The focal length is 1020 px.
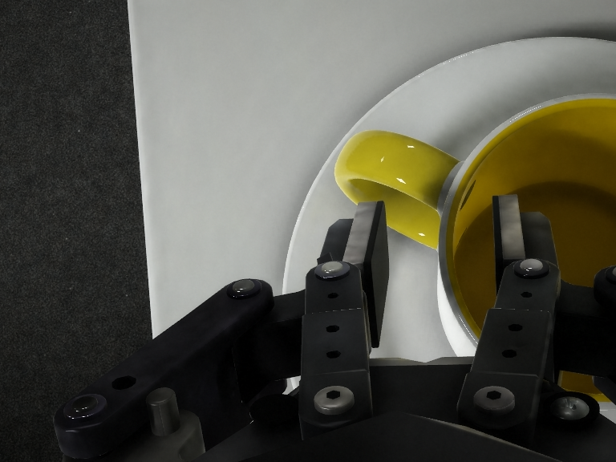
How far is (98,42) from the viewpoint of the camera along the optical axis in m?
1.382

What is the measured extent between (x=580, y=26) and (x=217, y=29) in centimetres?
13.7

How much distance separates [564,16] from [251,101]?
121mm

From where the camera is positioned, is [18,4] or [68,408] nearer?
[68,408]

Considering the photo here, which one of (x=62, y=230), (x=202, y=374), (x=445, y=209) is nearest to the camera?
(x=202, y=374)

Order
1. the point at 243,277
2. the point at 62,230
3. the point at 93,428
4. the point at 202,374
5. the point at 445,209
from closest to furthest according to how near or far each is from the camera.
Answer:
the point at 93,428
the point at 202,374
the point at 445,209
the point at 243,277
the point at 62,230

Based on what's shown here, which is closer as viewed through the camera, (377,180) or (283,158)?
(377,180)

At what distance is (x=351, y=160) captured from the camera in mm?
291

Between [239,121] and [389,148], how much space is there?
0.384ft

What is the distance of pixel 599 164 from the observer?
1.044 feet

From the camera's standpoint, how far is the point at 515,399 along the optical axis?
160 millimetres

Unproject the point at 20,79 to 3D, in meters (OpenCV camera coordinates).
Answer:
(-0.391, -0.207, 1.386)

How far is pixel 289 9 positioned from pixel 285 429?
0.809ft

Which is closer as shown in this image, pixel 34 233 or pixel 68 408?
pixel 68 408

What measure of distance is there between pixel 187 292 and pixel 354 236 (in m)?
0.149

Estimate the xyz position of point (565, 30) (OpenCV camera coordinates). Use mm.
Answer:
(95, -74, 375)

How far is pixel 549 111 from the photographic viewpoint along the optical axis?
266mm

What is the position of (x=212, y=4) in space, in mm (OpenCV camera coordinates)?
(-37, -88, 395)

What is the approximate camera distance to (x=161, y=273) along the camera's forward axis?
0.377 meters

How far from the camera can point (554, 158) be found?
31.7cm

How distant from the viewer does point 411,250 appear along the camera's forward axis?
362mm

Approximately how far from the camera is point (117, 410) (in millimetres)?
180

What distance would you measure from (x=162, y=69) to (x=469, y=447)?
29.2 cm
